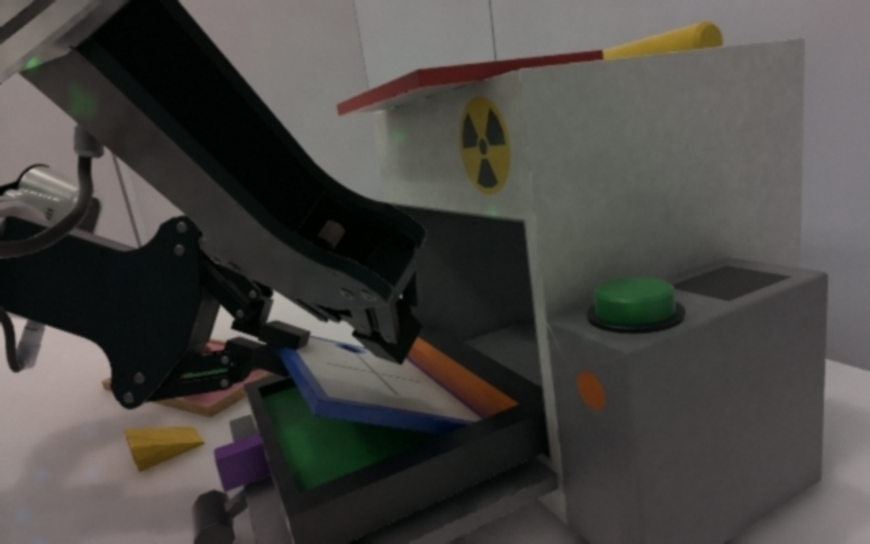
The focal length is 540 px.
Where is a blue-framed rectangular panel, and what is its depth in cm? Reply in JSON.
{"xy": [359, 386], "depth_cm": 21.4}
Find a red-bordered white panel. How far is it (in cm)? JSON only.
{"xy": [416, 85], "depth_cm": 18.0}
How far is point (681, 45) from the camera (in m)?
0.255
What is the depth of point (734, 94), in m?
0.213
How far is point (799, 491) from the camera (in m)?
0.207
